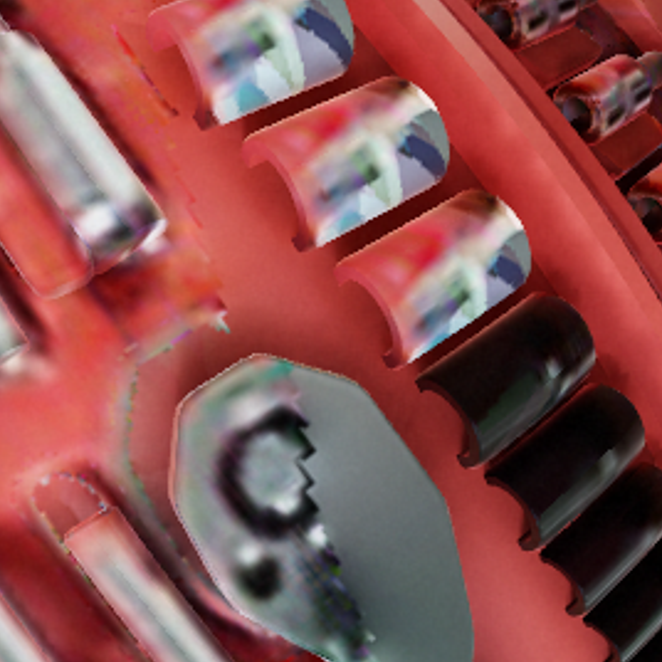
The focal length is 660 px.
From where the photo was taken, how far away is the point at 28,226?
6.9cm

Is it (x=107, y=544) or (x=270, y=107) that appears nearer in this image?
(x=107, y=544)

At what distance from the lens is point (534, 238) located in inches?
3.74

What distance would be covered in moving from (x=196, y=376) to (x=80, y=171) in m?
0.03

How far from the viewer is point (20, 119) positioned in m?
0.07

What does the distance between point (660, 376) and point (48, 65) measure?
0.10m

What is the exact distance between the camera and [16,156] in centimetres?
7.0

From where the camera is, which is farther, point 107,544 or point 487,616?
point 487,616

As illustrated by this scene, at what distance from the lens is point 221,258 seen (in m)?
0.08

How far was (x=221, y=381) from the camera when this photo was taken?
0.233ft

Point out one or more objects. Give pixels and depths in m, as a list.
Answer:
- bit socket (658, 191): 0.104 m
- ratchet wrench (384, 596): 0.072 m
- short socket (426, 295): 0.079 m

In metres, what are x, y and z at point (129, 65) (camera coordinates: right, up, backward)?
(-0.027, 0.037, -0.083)

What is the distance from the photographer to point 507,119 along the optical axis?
8.7 cm

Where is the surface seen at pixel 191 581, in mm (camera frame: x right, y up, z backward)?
(-15, -31, -74)

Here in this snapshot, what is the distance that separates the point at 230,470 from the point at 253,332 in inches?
0.77

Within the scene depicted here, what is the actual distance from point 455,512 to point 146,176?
0.199 feet

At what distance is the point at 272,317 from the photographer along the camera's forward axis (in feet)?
0.27
